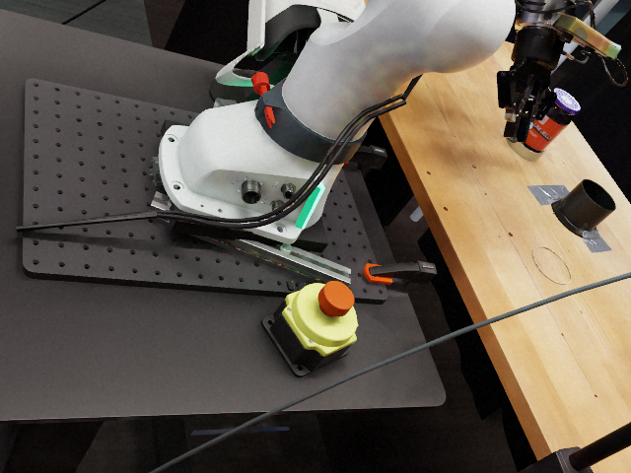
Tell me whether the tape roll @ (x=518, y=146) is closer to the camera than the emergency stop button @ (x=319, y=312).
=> no
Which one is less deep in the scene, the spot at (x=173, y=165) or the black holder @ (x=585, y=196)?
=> the spot at (x=173, y=165)
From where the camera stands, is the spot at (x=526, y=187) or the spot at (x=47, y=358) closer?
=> the spot at (x=47, y=358)
